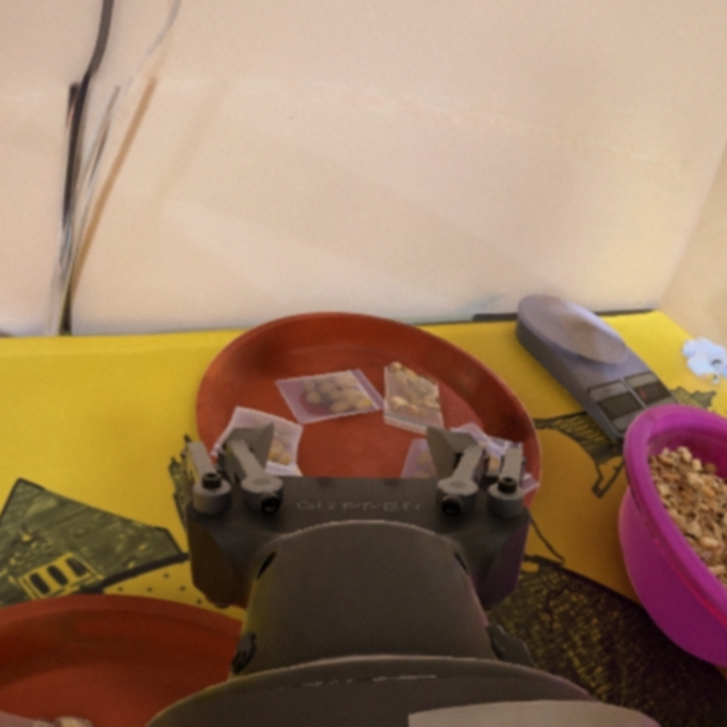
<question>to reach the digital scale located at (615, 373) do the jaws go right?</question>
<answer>yes</answer>
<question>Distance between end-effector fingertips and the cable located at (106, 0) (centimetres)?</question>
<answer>31.0cm</answer>
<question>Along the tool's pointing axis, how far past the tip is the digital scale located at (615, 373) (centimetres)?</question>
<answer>22.2cm</answer>
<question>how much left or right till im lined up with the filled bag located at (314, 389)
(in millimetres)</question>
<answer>24mm left</answer>
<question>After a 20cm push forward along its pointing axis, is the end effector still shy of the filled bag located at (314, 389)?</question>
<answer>no</answer>
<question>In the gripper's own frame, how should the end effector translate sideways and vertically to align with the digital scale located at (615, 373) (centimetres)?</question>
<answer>29.8cm right, 2.1cm down</answer>
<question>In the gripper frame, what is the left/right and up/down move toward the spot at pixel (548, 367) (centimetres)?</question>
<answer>21.5cm right, 1.4cm down</answer>
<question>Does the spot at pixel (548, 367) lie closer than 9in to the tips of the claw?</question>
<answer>no</answer>
